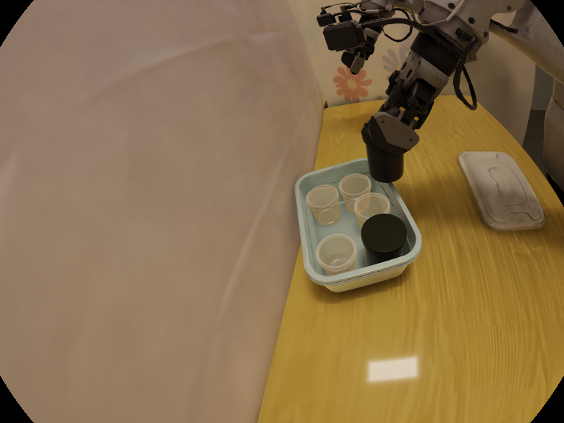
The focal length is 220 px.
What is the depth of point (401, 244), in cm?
24.9
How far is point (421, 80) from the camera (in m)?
0.176
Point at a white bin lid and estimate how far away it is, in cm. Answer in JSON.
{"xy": [491, 192], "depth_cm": 29.8}
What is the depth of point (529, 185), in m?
0.261
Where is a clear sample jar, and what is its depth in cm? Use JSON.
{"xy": [353, 190], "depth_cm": 36.3}
